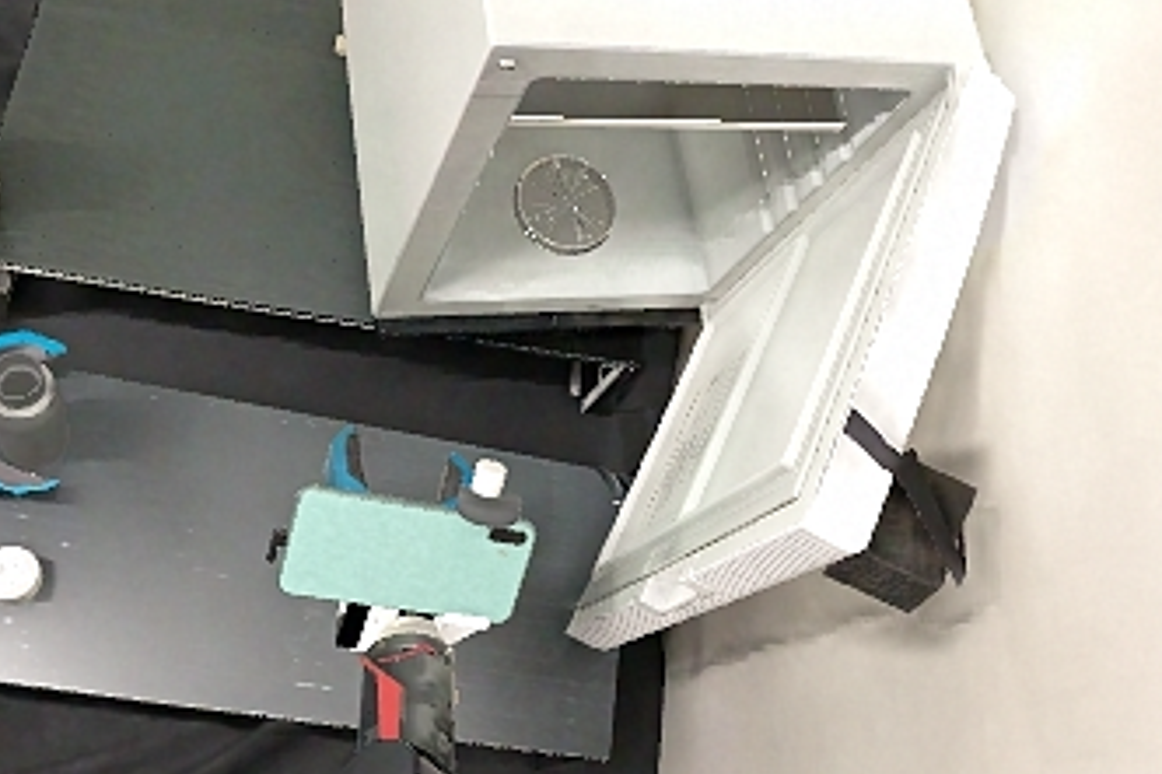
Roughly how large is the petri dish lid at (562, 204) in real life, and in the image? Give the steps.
Physical size ~ 9.2 cm
Endpoints: (515, 204), (615, 204)
Size in the image = 615 - 515 = 100 px
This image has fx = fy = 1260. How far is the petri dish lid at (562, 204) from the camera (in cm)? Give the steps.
Depth = focal length * physical size / size in the image = 1260 * 9.2 / 100 = 115.9 cm
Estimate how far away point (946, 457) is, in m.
0.83
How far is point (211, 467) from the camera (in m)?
1.05
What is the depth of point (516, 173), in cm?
114.5
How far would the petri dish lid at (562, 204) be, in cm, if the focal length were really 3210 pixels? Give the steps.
Depth = focal length * physical size / size in the image = 3210 * 9.2 / 100 = 295.3 cm
